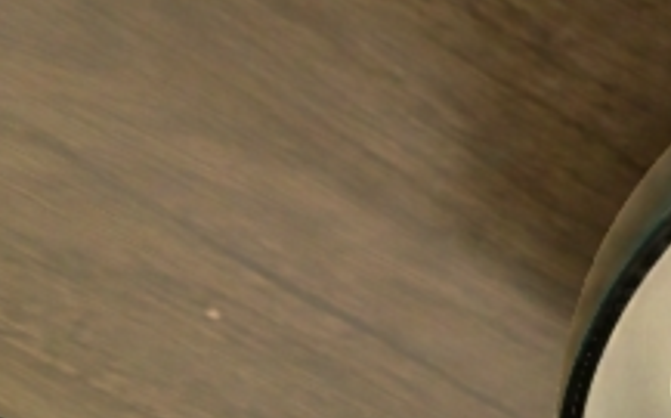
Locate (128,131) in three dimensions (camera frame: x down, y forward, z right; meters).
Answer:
(-0.014, 0.226, -0.036)

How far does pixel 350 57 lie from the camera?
0.217m

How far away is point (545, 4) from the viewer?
209 mm

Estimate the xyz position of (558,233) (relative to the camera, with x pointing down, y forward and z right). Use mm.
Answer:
(4, 222, 39)

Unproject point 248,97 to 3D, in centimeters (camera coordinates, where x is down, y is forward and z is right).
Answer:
(-1.9, 22.1, -1.5)

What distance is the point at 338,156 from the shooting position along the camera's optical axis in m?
0.223

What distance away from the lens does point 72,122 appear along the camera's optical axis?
227mm

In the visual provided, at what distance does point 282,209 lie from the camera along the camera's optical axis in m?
0.228

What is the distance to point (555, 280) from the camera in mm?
226

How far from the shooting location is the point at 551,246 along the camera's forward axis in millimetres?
223

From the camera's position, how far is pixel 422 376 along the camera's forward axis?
0.235 meters

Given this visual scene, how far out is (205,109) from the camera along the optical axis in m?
0.223
